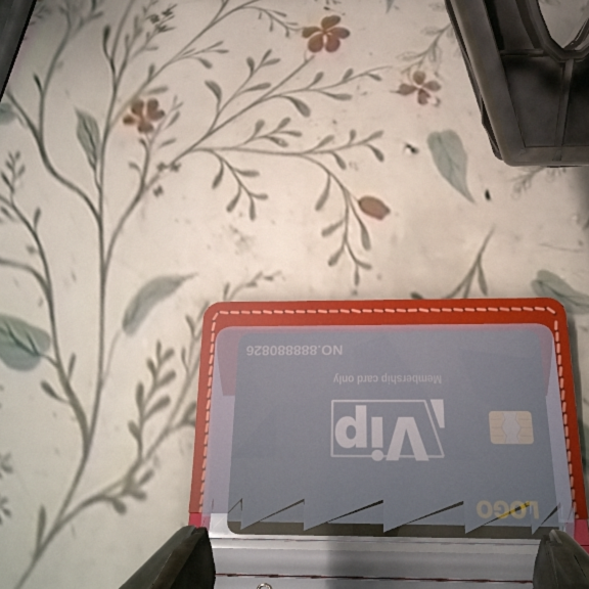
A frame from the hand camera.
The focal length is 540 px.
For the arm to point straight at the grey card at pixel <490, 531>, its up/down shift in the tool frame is 31 mm down.
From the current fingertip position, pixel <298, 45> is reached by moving 33 mm left, 77 mm up and 172 mm forward.
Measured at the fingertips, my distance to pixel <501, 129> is 75 mm.
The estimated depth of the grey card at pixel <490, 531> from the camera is 138 mm.
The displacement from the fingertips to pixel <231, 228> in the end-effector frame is 49 mm left, 22 mm up and 109 mm forward.
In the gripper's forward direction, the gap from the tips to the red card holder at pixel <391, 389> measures 59 mm.
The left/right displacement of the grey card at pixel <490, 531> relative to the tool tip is 31 mm right.
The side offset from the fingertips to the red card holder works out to 5 mm right.
